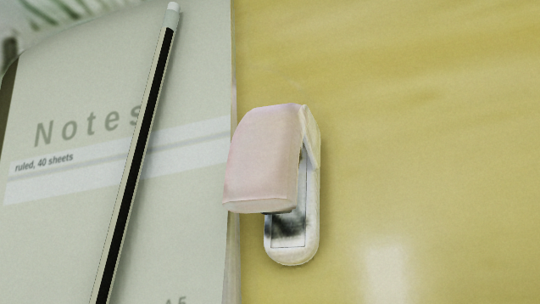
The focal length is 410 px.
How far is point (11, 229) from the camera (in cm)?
21.8
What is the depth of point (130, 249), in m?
0.19
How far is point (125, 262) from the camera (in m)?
0.19
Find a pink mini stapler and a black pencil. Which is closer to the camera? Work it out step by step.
Pink mini stapler: at (275, 161), depth ≈ 13.8 cm
Black pencil: at (119, 212), depth ≈ 18.6 cm
Depths: 13.8 < 18.6
Closer: pink mini stapler
